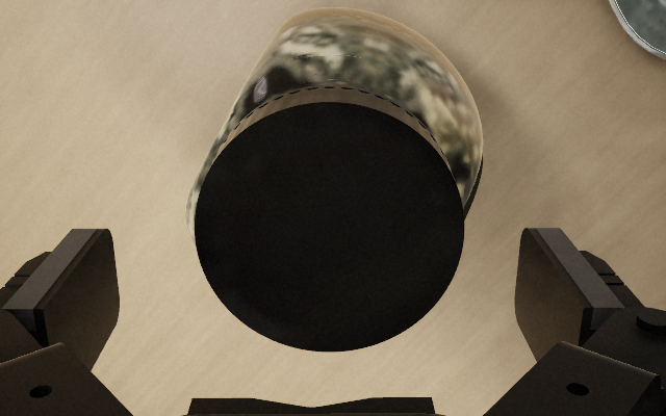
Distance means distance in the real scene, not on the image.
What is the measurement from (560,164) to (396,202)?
0.391 ft

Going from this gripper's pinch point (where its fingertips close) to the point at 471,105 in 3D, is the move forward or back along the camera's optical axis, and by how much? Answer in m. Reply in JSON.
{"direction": "forward", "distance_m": 0.038}

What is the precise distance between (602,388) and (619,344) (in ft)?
0.07

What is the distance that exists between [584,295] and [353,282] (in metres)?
0.06

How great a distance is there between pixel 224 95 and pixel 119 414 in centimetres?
18.3

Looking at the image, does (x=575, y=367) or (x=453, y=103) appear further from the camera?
(x=453, y=103)

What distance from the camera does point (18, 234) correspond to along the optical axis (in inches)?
10.51

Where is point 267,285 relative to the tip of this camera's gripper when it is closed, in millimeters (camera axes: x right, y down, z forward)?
(-12, 7, 12)

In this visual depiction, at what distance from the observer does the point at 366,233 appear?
0.537 ft

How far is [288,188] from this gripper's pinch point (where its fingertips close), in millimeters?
17

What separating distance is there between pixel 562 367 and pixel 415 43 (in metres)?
0.12

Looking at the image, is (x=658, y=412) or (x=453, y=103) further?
(x=453, y=103)

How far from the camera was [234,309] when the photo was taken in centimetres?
17.1

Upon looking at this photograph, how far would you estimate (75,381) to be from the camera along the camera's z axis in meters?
0.08

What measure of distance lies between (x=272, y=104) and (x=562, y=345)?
0.313ft

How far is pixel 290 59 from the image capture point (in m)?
0.18

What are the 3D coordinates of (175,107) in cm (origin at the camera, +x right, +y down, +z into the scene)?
(-5.6, -3.5, 25.0)

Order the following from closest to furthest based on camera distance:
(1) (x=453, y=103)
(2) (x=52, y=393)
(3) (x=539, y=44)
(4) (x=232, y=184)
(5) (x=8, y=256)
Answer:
1. (2) (x=52, y=393)
2. (4) (x=232, y=184)
3. (1) (x=453, y=103)
4. (3) (x=539, y=44)
5. (5) (x=8, y=256)

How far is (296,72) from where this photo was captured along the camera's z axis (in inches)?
6.99

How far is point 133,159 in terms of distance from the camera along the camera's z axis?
25.7 centimetres

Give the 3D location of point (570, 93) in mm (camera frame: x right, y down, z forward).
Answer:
(83, -40, 249)

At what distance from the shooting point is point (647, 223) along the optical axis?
26.6 centimetres

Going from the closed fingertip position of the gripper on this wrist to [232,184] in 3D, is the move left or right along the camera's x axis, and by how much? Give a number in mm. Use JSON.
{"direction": "left", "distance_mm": 19}

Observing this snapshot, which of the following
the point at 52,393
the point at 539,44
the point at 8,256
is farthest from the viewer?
the point at 8,256

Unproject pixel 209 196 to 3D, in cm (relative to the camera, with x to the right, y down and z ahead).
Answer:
(-2.8, -0.3, 16.0)

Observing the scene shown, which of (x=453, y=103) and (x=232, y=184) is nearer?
(x=232, y=184)

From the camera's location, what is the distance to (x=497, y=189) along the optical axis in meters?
0.26
